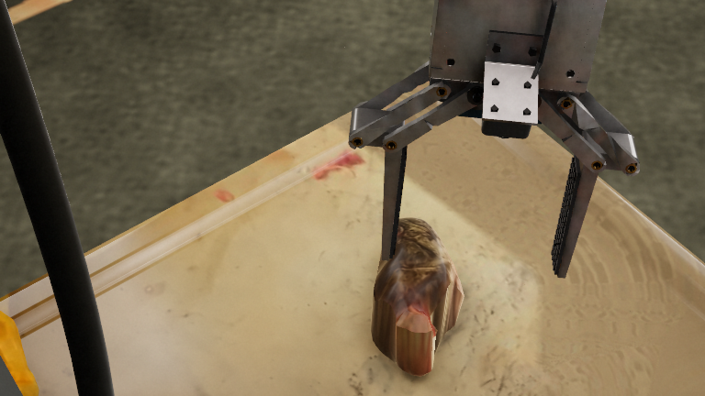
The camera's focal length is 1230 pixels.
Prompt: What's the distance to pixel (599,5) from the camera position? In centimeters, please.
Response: The camera depth at pixel (599,5) is 59.8cm.

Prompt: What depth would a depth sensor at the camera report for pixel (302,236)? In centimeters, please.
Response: Pixel (302,236) is at a depth of 100.2cm.

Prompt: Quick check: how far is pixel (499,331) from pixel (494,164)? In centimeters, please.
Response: Measured point to point, pixel (499,331) and pixel (494,164) are 17.5cm apart.

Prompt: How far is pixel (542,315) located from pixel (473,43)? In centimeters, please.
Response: As the crow flies, pixel (542,315) to pixel (473,43) is 37.7cm.

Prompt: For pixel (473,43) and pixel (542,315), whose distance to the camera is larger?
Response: Between pixel (473,43) and pixel (542,315), the greater distance from the camera belongs to pixel (542,315).

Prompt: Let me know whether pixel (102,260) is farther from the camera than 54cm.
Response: yes

